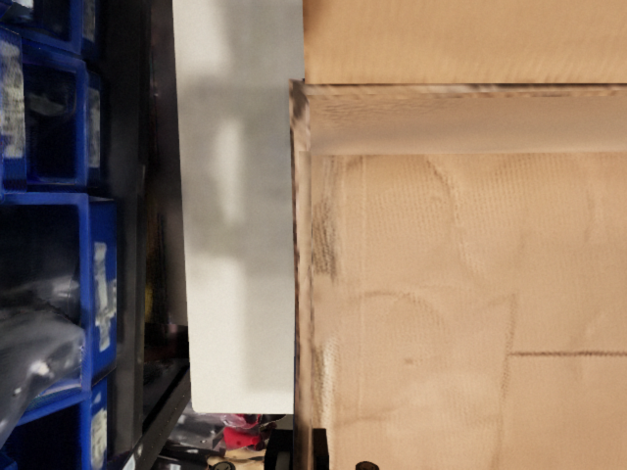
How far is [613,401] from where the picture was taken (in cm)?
22.2

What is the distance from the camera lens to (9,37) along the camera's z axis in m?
0.26

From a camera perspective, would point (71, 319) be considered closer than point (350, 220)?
No

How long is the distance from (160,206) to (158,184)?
4.7 centimetres

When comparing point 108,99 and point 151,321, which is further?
point 151,321

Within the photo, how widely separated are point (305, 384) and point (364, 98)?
74 millimetres

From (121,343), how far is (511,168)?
1.582ft

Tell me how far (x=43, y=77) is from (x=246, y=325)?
1.170 ft

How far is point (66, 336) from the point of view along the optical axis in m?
0.32

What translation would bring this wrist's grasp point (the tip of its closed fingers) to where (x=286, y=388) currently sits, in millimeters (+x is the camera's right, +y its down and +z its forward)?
(-30, 122, 307)

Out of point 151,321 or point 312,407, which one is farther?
point 151,321

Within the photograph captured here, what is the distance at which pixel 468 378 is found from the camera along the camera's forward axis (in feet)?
0.72

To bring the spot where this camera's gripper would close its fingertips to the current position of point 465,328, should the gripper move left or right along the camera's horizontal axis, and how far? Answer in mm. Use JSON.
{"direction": "right", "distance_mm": 104}

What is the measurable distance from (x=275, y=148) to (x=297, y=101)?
31.6 centimetres

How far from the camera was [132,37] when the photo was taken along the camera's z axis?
0.39 metres

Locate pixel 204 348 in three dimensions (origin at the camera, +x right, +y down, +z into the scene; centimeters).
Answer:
(-14.1, 14.6, 42.7)

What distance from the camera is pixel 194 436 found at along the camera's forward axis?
842 mm

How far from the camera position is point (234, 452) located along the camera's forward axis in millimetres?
942

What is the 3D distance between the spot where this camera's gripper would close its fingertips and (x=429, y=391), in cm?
12.6

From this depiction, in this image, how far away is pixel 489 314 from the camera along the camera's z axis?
21.2 cm

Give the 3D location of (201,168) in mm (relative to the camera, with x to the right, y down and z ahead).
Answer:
(-132, -78, 388)

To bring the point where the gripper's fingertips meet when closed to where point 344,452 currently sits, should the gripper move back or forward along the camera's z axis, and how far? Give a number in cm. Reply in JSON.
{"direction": "forward", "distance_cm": 10.0}

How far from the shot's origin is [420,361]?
21.7 centimetres

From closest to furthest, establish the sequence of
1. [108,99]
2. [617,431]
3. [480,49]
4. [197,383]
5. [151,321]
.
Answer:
[480,49], [617,431], [108,99], [197,383], [151,321]

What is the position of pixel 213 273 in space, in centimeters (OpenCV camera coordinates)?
(-12.4, 4.8, 41.0)

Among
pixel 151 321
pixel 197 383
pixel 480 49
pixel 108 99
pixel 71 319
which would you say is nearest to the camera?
pixel 480 49

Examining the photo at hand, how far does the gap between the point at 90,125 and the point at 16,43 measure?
10.2cm
